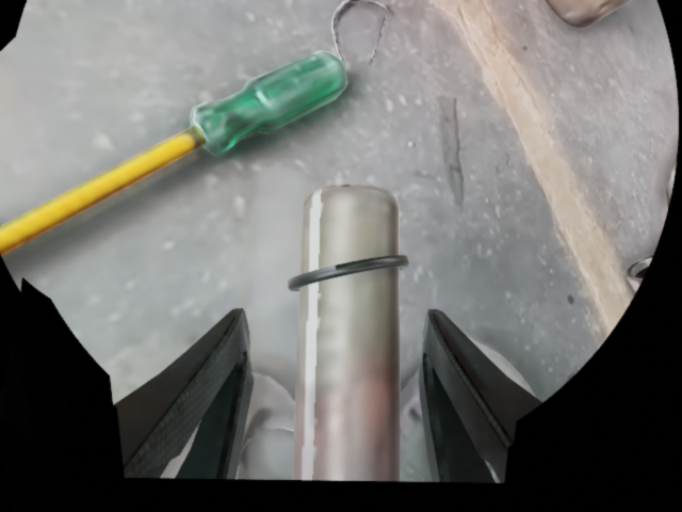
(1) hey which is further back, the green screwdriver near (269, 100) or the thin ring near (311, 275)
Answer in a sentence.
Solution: The farther one is the green screwdriver.
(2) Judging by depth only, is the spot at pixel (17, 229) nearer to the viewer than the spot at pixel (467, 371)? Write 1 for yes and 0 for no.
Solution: 0
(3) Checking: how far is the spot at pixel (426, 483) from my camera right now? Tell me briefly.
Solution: Depth: 1.6 cm.
